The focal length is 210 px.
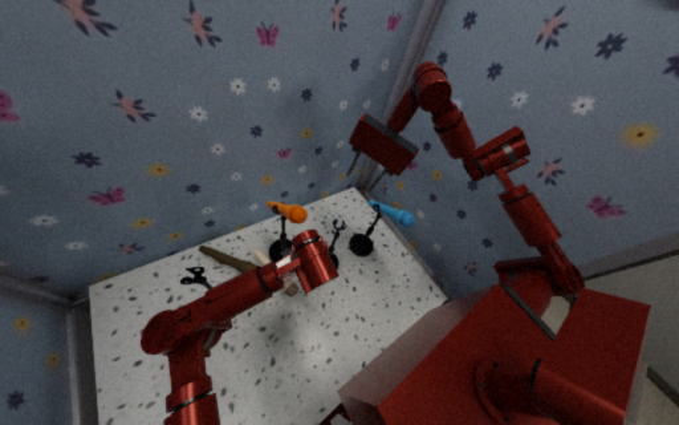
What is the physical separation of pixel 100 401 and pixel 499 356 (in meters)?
0.91

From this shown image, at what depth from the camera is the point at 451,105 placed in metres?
0.42

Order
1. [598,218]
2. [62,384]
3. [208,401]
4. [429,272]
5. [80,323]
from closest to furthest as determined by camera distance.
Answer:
[208,401] < [598,218] < [62,384] < [80,323] < [429,272]

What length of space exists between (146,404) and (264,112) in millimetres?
828

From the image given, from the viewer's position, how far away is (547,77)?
0.49 m

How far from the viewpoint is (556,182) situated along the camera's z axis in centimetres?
54.0

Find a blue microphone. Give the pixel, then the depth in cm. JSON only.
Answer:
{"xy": [399, 218], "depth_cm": 64.6}

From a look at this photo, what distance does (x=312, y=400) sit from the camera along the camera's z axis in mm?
622

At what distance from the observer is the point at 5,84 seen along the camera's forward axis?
0.32m

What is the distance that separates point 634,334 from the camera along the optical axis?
0.17 m

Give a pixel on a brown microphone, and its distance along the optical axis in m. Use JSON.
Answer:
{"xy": [216, 256], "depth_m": 0.771}

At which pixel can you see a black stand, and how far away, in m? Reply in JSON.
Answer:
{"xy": [206, 283], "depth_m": 0.525}

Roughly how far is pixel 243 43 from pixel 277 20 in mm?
89

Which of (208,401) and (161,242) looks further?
(161,242)

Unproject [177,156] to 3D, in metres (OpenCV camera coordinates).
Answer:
(-0.412, -0.143, 0.535)

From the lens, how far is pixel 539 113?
52.3cm

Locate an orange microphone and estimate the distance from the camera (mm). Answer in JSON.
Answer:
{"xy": [297, 214], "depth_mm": 537}

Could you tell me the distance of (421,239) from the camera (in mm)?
1001

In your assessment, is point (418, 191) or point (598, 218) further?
point (418, 191)

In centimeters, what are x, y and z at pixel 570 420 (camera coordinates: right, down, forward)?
(16.0, 14.3, 14.5)

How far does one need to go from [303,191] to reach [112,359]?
2.536 ft
